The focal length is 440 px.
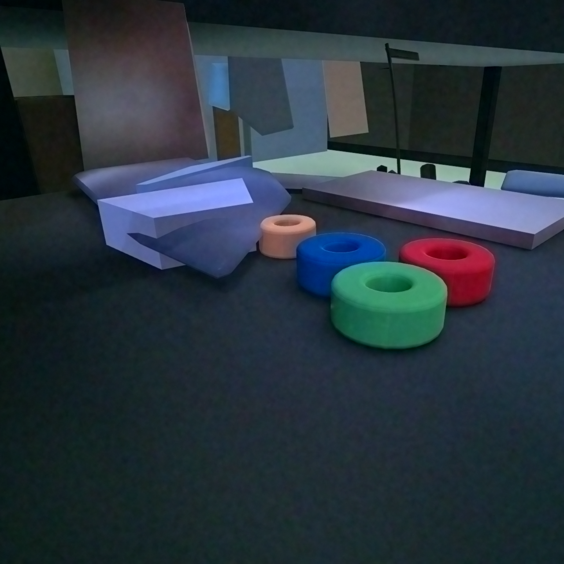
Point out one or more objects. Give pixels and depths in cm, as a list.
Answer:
- green toy ring [413,313]: 13.2 cm
- long board [538,217]: 23.2 cm

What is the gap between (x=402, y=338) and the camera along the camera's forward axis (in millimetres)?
135

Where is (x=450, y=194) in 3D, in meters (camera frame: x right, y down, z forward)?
(0.108, -0.056, 0.284)

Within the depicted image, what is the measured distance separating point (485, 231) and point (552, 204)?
0.061 m

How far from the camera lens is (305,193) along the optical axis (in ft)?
1.044

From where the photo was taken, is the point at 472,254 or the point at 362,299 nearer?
the point at 362,299

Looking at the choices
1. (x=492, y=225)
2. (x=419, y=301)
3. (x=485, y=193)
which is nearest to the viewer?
(x=419, y=301)

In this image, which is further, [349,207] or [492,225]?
[349,207]

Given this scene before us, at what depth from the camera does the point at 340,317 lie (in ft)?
0.470

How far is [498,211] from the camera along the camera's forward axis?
245mm

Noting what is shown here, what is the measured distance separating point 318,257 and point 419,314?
0.160ft

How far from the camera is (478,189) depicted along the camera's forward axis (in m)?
0.293

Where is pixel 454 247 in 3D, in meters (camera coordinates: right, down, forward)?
(0.069, -0.014, 0.176)

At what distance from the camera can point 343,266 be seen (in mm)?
164

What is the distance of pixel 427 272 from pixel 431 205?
4.80 inches

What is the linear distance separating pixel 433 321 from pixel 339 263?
4.2 centimetres

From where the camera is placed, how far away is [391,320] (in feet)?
0.434

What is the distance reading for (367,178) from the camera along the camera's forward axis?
340 mm
